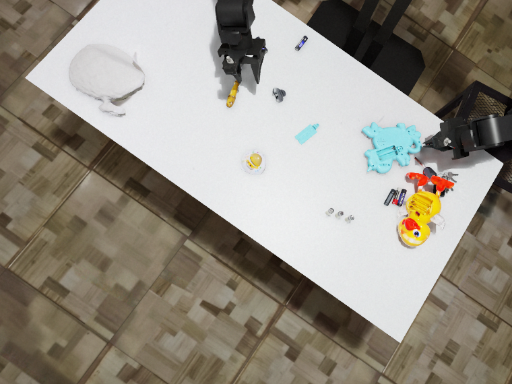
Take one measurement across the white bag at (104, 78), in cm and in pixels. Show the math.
Real size ≈ 15.3 cm
Opposite edges: (89, 96), (126, 53)
Size in the image = √((126 - 89)² + (96 - 53)²) = 57 px
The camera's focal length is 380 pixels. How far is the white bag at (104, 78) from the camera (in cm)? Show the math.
Depth = focal length × real size / size in the image = 380 × 15.3 / 57 = 102.0 cm
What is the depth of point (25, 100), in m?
1.885
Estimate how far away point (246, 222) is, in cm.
100.0
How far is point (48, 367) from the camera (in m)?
1.699
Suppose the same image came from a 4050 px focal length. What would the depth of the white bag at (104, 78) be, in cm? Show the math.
Depth = focal length × real size / size in the image = 4050 × 15.3 / 57 = 1087.1 cm
